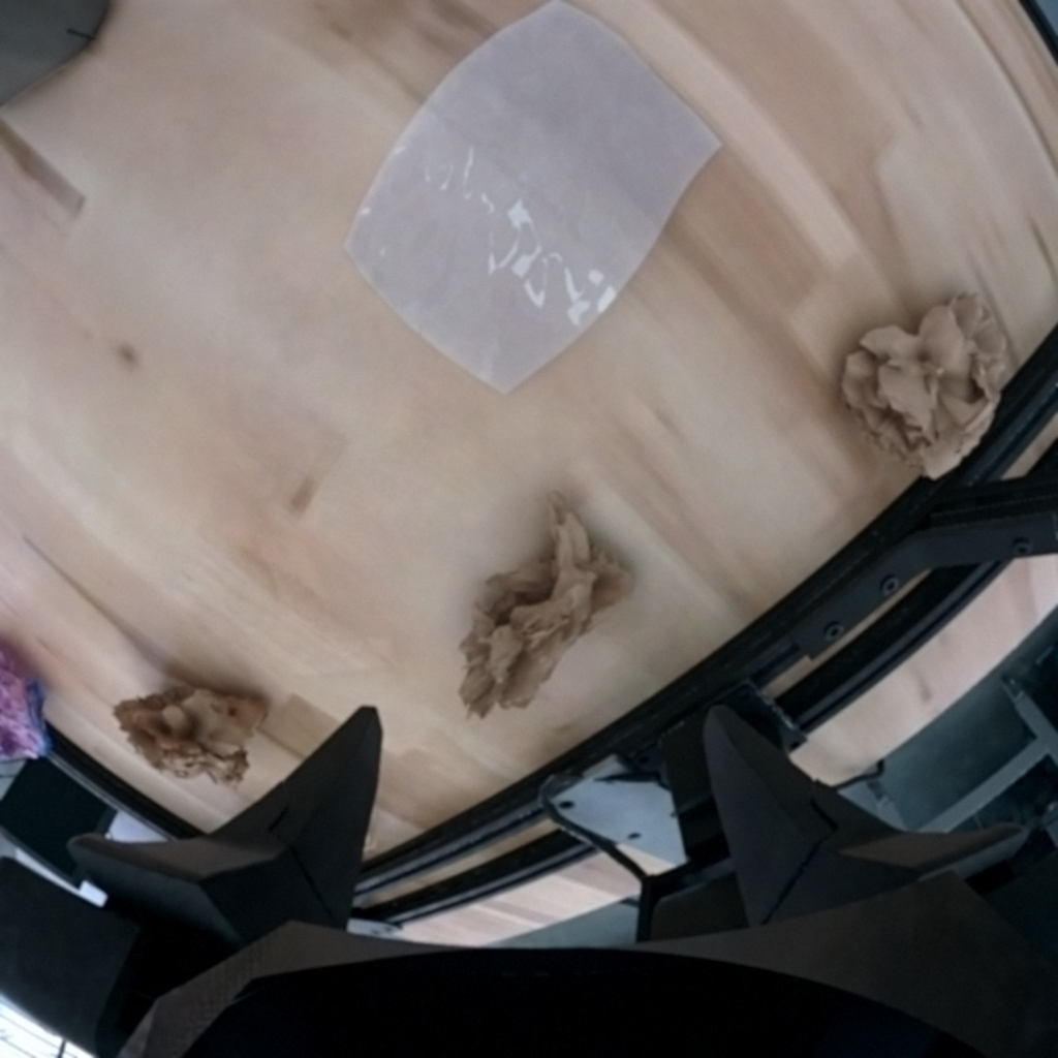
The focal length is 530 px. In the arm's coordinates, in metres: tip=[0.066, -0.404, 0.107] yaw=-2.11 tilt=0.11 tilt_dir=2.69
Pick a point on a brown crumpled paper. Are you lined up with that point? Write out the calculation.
Brown crumpled paper: at (548, 623)
Going straight down, the gripper lands at: (539, 551)
Error right in the image ~ 0.002 m
Error up in the image ~ -0.001 m
Image right, in the arm's axes = (cos(yaw), sin(yaw)) = (cos(-2.11), sin(-2.11)) = (-0.513, -0.858)
Image up, in the arm's axes = (-sin(yaw), cos(yaw)) = (0.858, -0.513)
Move = error right * image right + error up * image up = 0.002 * (-0.513, -0.858) + (-0.001) * (0.858, -0.513) = (-0.002, -0.001) m
Target = tip + move = (0.066, -0.404) + (-0.002, -0.001) = (0.064, -0.405) m
Distance to move = sqrt((-0.002)**2 + (-0.001)**2) = 0.002 m
Lined up (within 0.02 m)? 0.002 < 0.02, so yes
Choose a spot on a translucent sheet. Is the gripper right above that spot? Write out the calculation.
Translucent sheet: at (542, 224)
Going straight down, the gripper lands at: (539, 551)
Error right in the image ~ 0.000 m
Error up in the image ~ 0.115 m
Image right, in the arm's axes = (cos(yaw), sin(yaw)) = (cos(-2.11), sin(-2.11)) = (-0.513, -0.858)
Image up, in the arm's axes = (-sin(yaw), cos(yaw)) = (0.858, -0.513)
Move = error right * image right + error up * image up = 0.000 * (-0.513, -0.858) + 0.115 * (0.858, -0.513) = (0.099, -0.059) m
Target = tip + move = (0.066, -0.404) + (0.099, -0.059) = (0.165, -0.463) m
Distance to move = sqrt(0.099**2 + (-0.059)**2) = 0.115 m
Lined up (within 0.02 m)? 0.115 >= 0.02, so no
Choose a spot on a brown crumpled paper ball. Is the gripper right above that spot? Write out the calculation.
Brown crumpled paper ball: at (182, 722)
Going straight down, the gripper lands at: (539, 551)
Error right in the image ~ -0.166 m
Error up in the image ~ -0.073 m
Image right, in the arm's axes = (cos(yaw), sin(yaw)) = (cos(-2.11), sin(-2.11)) = (-0.513, -0.858)
Image up, in the arm's axes = (-sin(yaw), cos(yaw)) = (0.858, -0.513)
Move = error right * image right + error up * image up = -0.166 * (-0.513, -0.858) + (-0.073) * (0.858, -0.513) = (0.023, 0.180) m
Target = tip + move = (0.066, -0.404) + (0.023, 0.180) = (0.089, -0.224) m
Distance to move = sqrt(0.023**2 + 0.180**2) = 0.181 m
Lined up (within 0.02 m)? 0.181 >= 0.02, so no
